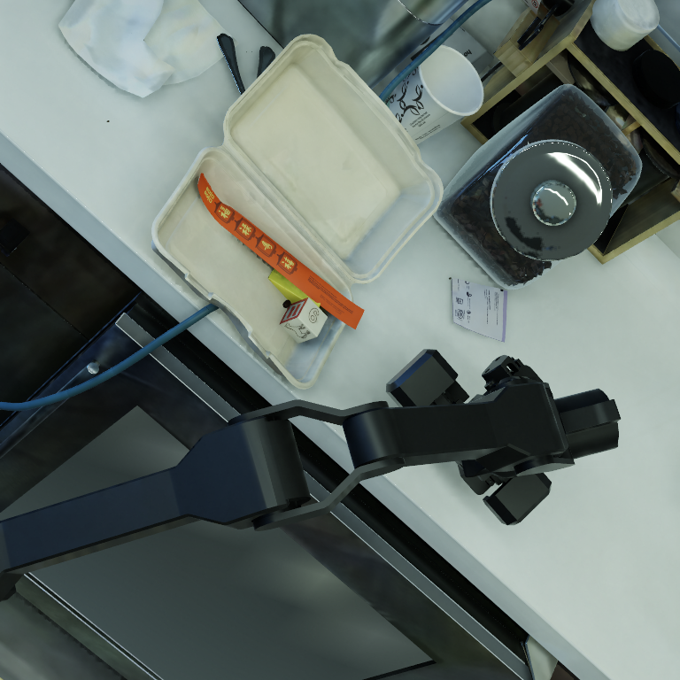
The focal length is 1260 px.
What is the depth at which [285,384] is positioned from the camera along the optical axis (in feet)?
4.15

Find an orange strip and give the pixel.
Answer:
(275, 258)

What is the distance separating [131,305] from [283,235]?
0.560 feet

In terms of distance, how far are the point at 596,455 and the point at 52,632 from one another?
3.052 ft

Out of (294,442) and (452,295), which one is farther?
(452,295)

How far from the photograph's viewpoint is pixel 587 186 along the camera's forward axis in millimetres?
1343

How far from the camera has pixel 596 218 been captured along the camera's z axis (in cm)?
135.3

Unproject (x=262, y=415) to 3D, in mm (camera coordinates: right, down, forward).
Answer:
(-57, 56, 927)

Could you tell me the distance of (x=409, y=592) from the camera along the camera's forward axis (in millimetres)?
1341

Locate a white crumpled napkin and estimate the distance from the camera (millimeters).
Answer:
[144,43], 1299 millimeters

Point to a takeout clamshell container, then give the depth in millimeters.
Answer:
[347,187], 1361 millimeters

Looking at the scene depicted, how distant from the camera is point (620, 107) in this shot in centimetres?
148.5

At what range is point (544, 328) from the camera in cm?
150.5

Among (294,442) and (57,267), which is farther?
(57,267)

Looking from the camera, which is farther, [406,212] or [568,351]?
[568,351]

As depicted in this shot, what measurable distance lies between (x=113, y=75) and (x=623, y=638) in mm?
811

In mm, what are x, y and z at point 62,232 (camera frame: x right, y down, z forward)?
(-282, -109, 1282)

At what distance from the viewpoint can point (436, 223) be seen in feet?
4.82

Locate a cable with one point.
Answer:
(172, 332)

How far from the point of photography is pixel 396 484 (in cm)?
129.5

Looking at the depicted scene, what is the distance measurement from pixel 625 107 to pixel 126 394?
25.44 inches

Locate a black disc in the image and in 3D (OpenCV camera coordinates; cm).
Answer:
(654,77), at (36.1, -30.1, 144.8)
